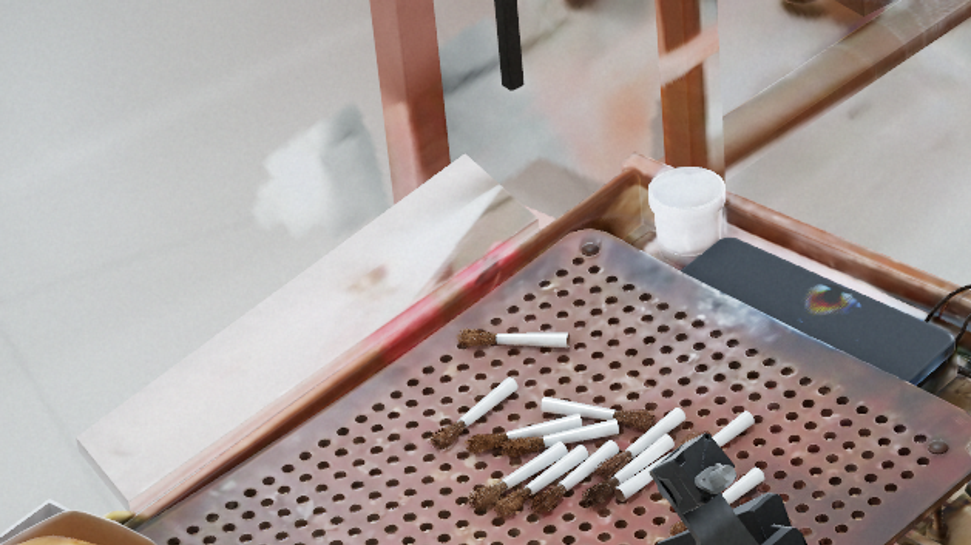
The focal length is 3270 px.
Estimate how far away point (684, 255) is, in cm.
201.1
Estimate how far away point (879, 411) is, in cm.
182.0
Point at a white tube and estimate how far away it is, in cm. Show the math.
Position in the image: (607, 414)
Opposite edges: (542, 401), (654, 421)
Span in pixels = √((654 − 542)² + (421 − 401)²) = 114 px
True span ≈ 6.5 cm
Depth = focal length × true span ÷ span in pixels = 3270 × 6.5 ÷ 114 = 186.4 cm
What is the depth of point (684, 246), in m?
2.005
